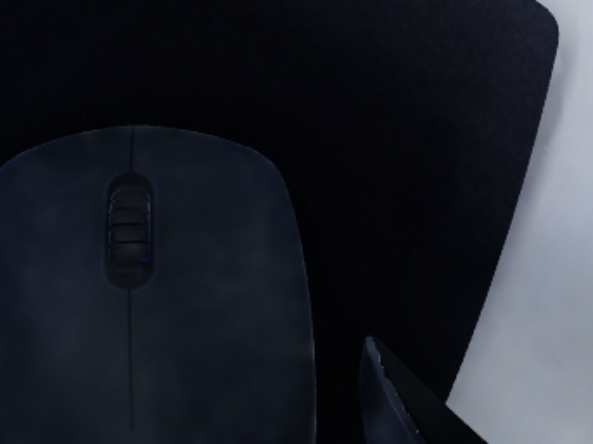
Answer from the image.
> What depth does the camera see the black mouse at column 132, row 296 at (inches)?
Close to 3.7 in.
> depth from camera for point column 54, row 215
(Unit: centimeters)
Roughly 9.9 cm from the viewpoint.
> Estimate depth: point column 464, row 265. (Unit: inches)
Maybe 5.3 in.
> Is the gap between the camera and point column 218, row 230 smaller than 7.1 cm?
No.
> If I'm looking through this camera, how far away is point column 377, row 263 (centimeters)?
Approximately 13.1 cm.
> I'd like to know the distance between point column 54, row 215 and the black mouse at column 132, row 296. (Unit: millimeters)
I'd say 20 mm.
